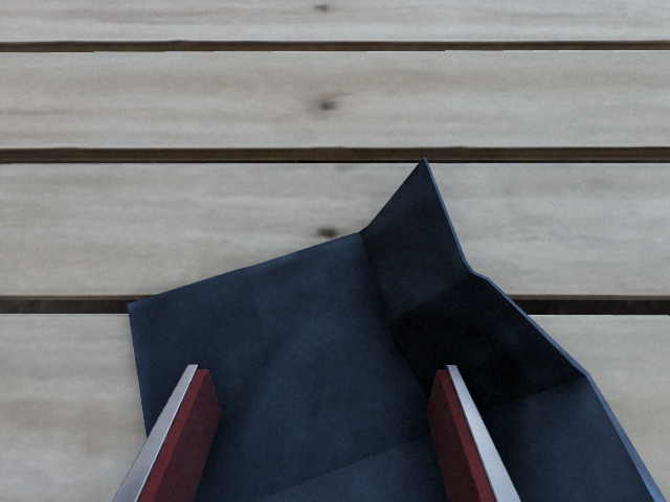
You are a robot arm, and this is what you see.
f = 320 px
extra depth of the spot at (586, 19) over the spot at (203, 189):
0.034 m
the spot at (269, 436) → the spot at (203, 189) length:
0.105 m
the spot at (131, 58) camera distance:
0.170 m
